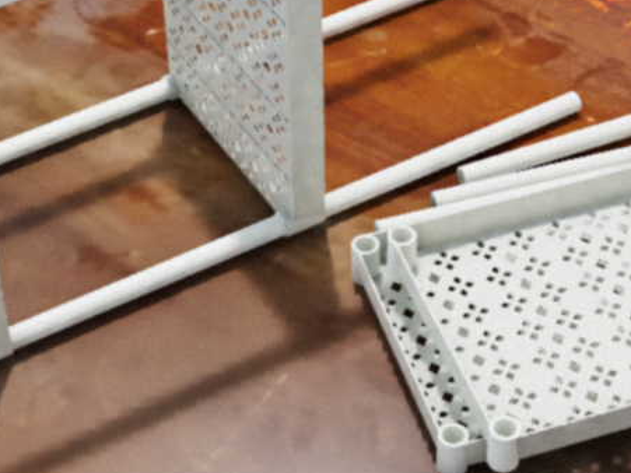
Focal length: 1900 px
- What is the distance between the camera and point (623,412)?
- It's roughly 118 centimetres from the lens.
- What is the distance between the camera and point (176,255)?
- It's roughly 136 centimetres from the lens.
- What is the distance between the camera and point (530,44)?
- It's roughly 152 centimetres from the lens.
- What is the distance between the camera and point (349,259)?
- It's roughly 136 centimetres from the lens.
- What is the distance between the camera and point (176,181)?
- It's roughly 142 centimetres from the lens.
